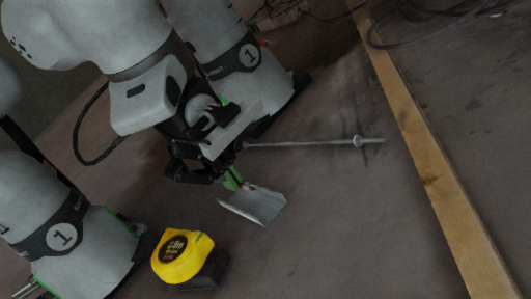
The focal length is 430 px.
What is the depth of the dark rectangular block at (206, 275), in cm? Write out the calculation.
True span ~ 6.6 cm
Edge pixels: (190, 289), (230, 255)
Apparent span = sqrt((230 - 190)**2 + (289 - 255)**2) = 52 px
Depth = focal length * true span / apparent span = 430 * 6.6 / 52 = 54.6 cm
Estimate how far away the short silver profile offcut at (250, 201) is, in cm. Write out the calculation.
True span ~ 5.0 cm
Edge pixels: (243, 216), (259, 185)
Apparent span = sqrt((259 - 243)**2 + (216 - 185)**2) = 35 px
Depth = focal length * true span / apparent span = 430 * 5.0 / 35 = 61.4 cm
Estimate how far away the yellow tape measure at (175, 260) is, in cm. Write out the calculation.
True span ~ 6.8 cm
Edge pixels: (164, 281), (193, 231)
Apparent span = sqrt((193 - 164)**2 + (281 - 231)**2) = 58 px
Depth = focal length * true span / apparent span = 430 * 6.8 / 58 = 50.4 cm
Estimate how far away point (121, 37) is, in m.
0.40
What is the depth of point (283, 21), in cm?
125.1
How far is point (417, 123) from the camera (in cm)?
51.4
